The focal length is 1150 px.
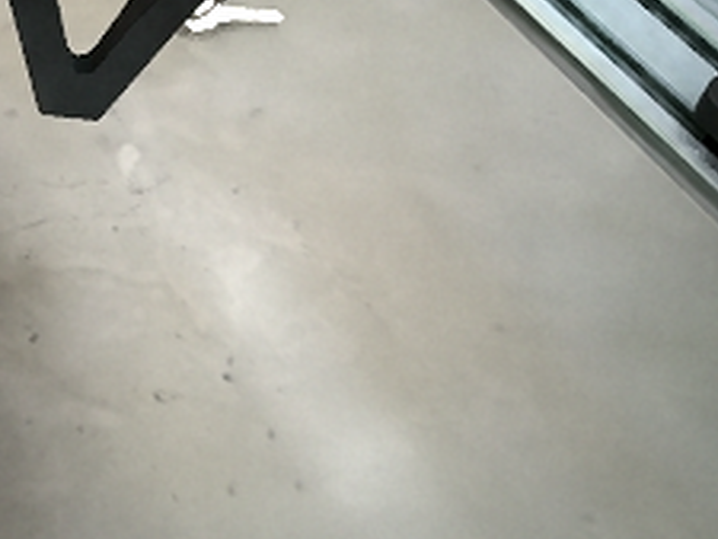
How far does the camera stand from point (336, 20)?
0.403m

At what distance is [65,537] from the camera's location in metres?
0.274

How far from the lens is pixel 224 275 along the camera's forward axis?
1.083 ft

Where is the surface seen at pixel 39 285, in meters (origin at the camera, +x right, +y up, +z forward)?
(-0.090, -0.005, 0.315)

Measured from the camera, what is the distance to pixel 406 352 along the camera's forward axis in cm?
32.8

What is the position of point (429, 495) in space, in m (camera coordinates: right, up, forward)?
(0.017, -0.058, 0.303)

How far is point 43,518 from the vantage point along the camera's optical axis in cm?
27.6

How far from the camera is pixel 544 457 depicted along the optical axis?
12.48 inches

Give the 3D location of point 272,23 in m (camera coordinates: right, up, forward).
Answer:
(-0.030, 0.085, 0.397)

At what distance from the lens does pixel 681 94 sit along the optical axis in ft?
1.350

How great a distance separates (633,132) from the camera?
406 mm

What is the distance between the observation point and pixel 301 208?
0.351 metres

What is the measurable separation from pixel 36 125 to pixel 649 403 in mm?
196

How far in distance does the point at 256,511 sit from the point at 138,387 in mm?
46
